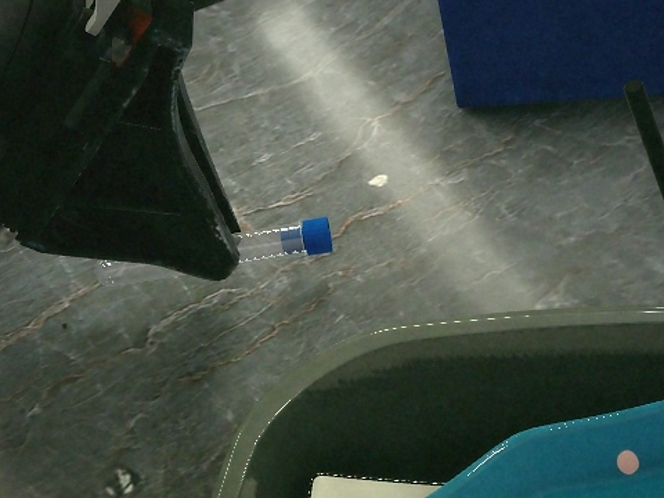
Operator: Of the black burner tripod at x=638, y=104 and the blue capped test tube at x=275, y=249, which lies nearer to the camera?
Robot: The black burner tripod
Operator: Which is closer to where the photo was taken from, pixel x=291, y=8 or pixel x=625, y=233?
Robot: Pixel x=625, y=233
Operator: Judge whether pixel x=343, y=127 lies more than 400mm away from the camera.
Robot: Yes
